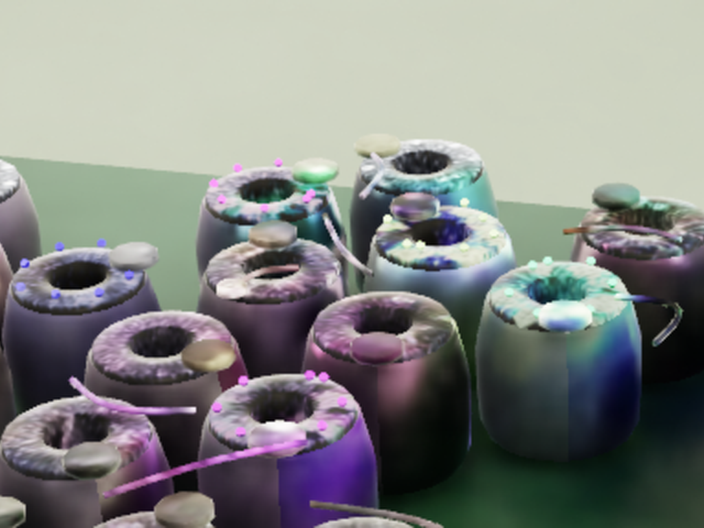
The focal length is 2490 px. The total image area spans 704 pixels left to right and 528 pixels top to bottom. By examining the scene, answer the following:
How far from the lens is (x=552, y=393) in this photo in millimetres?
755

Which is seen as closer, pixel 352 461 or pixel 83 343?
pixel 352 461

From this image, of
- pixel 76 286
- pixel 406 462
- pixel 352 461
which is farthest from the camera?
pixel 76 286

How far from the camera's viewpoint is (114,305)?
2.563 ft

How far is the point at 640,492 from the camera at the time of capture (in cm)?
75.1

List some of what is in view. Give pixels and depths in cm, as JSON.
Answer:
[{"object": "barrel-shaped container", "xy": [591, 384], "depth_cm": 75.5}]

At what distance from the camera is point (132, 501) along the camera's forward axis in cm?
69.5

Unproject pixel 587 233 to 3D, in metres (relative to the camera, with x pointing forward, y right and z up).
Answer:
(0.803, 0.076, 0.010)

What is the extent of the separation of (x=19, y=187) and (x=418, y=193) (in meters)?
0.142

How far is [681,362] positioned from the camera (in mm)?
804

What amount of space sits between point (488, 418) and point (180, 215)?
0.689 ft

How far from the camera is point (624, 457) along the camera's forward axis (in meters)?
0.769

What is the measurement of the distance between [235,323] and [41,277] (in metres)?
0.066

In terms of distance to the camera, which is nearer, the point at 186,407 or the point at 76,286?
the point at 186,407

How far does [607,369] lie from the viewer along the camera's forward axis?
0.756 metres

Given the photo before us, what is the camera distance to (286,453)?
687 mm

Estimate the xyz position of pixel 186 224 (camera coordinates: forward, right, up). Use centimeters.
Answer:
(93.6, -6.2, 1.5)

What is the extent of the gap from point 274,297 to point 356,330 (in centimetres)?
3.1
